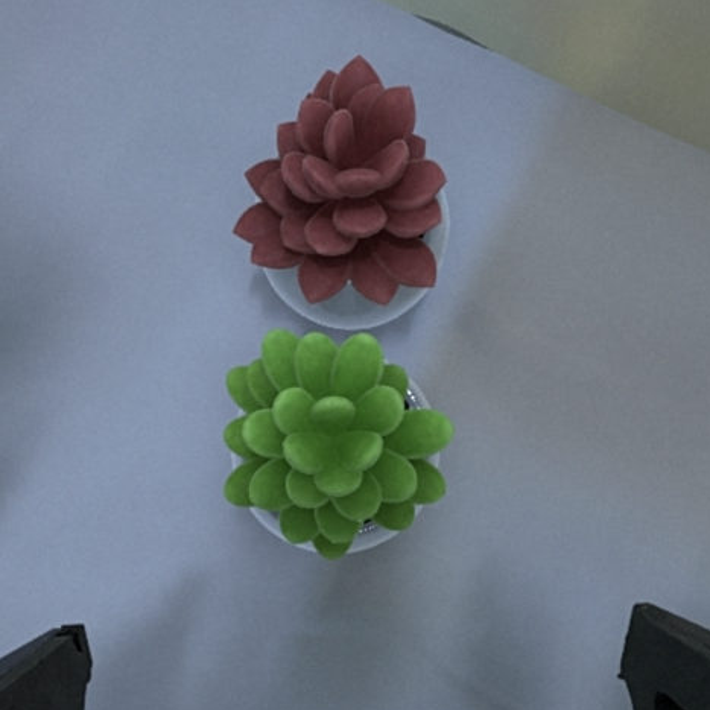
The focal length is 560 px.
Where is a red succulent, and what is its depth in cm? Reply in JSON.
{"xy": [348, 177], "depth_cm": 13.9}
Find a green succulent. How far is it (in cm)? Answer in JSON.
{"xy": [344, 487], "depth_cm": 12.7}
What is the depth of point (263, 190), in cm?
15.8
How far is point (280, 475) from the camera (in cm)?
14.3
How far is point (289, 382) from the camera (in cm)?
14.8
